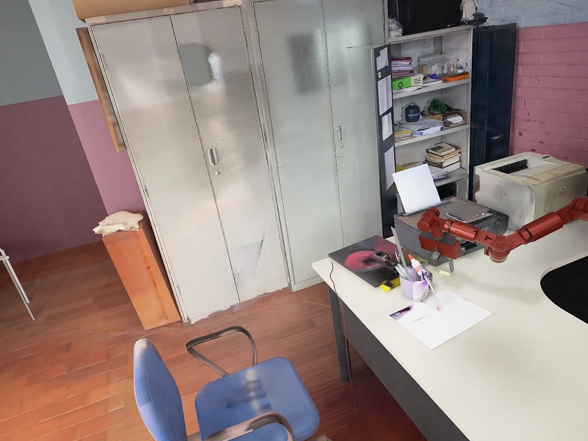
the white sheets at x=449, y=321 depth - 1.51 meters
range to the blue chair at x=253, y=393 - 1.72 meters
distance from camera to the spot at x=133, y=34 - 2.19 meters
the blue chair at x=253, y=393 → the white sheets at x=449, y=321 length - 0.85 meters
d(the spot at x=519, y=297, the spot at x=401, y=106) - 2.19 meters
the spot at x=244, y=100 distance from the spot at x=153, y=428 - 1.87 meters
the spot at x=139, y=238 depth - 2.70 meters
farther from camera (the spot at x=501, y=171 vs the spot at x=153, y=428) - the spot at x=501, y=171
